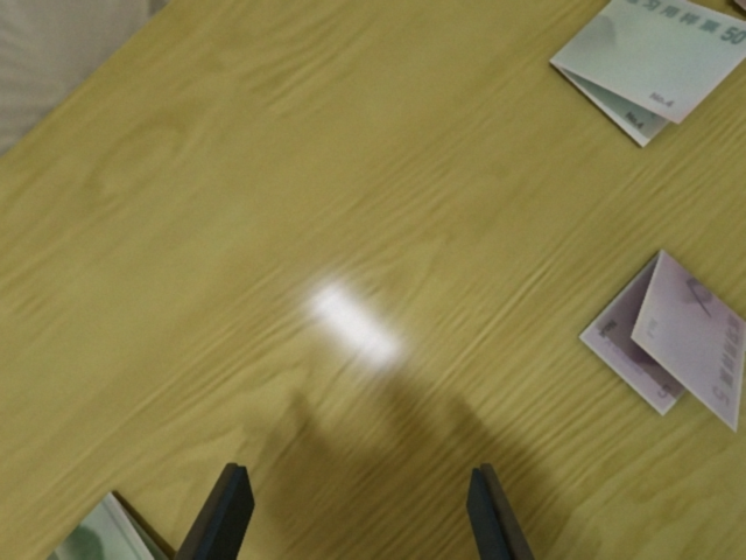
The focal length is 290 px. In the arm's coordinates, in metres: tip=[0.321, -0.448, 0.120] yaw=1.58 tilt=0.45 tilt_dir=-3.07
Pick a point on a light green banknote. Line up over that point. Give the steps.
Light green banknote: pixel (616, 62)
Going straight down, the gripper lands at: (367, 420)
Error right in the picture ~ 0.136 m
Error up in the picture ~ 0.194 m
Picture right, in the arm's axes = (cos(yaw), sin(yaw)) = (cos(1.58), sin(1.58)) = (-0.009, 1.000)
Picture up, in the arm's axes = (-sin(yaw), cos(yaw)) = (-1.000, -0.009)
Move = error right * picture right + error up * picture up = 0.136 * (-0.009, 1.000) + 0.194 * (-1.000, -0.009) = (-0.195, 0.134) m
Target = tip + move = (0.321, -0.448) + (-0.195, 0.134) = (0.126, -0.314) m
Distance to move = sqrt((-0.195)**2 + 0.134**2) = 0.237 m
Lined up already (within 0.02 m)? 0.237 >= 0.02, so no
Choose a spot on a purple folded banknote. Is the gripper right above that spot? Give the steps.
Purple folded banknote: pixel (663, 347)
Going straight down, the gripper lands at: (367, 420)
Error right in the picture ~ 0.135 m
Error up in the picture ~ 0.044 m
Picture right, in the arm's axes = (cos(yaw), sin(yaw)) = (cos(1.58), sin(1.58)) = (-0.009, 1.000)
Picture up, in the arm's axes = (-sin(yaw), cos(yaw)) = (-1.000, -0.009)
Move = error right * picture right + error up * picture up = 0.135 * (-0.009, 1.000) + 0.044 * (-1.000, -0.009) = (-0.045, 0.135) m
Target = tip + move = (0.321, -0.448) + (-0.045, 0.135) = (0.276, -0.313) m
Distance to move = sqrt((-0.045)**2 + 0.135**2) = 0.142 m
Lined up (within 0.02 m)? 0.142 >= 0.02, so no
